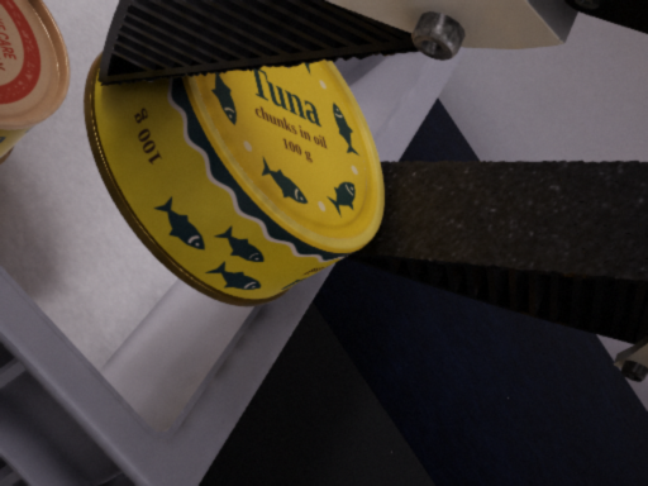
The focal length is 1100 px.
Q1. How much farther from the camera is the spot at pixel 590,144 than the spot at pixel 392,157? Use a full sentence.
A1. Relative to the spot at pixel 392,157, the spot at pixel 590,144 is further back by 15in.

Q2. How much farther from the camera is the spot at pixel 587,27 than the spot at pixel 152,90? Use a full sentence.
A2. Relative to the spot at pixel 152,90, the spot at pixel 587,27 is further back by 19in.

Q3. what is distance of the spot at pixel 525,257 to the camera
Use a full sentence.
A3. Measured from the camera, the spot at pixel 525,257 is 9in away.

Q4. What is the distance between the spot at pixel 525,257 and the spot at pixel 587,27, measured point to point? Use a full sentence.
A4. Going straight from the spot at pixel 525,257 to the spot at pixel 587,27 covers 21in.

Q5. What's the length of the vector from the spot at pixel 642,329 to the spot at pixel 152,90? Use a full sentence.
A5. The estimated distance from the spot at pixel 152,90 to the spot at pixel 642,329 is 5in.

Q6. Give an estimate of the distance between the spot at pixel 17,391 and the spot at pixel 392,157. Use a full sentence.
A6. Taking depth into account, the spot at pixel 17,391 and the spot at pixel 392,157 are 7in apart.

